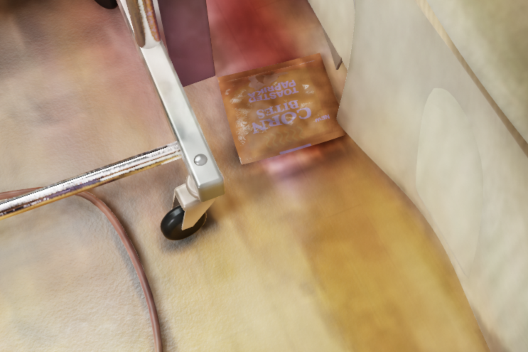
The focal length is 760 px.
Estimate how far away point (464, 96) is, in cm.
58.5
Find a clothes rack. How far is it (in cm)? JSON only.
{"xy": [194, 197], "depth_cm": 73.3}
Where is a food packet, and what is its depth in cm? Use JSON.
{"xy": [259, 123], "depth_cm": 82.8}
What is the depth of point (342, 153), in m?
0.827
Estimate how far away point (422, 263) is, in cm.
75.7
